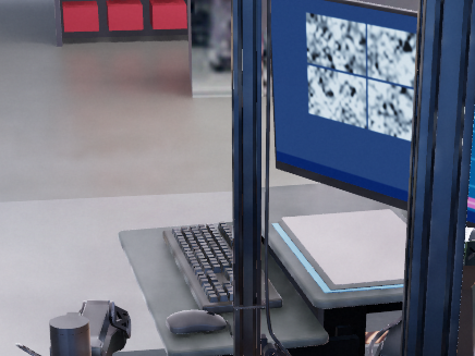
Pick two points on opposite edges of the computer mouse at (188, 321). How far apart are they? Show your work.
True size ≈ 10.9 cm
Opposite edges: (166, 324), (223, 318)
Size in the image = √((223 - 166)² + (324 - 318)²) = 57 px
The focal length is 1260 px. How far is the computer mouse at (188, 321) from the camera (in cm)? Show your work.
Depth = focal length · true size / size in the image = 1260 · 10.9 / 57 = 240.9 cm
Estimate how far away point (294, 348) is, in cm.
234.9
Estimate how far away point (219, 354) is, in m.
2.30
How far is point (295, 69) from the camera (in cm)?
247.6
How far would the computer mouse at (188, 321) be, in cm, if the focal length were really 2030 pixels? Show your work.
Depth = focal length · true size / size in the image = 2030 · 10.9 / 57 = 388.2 cm
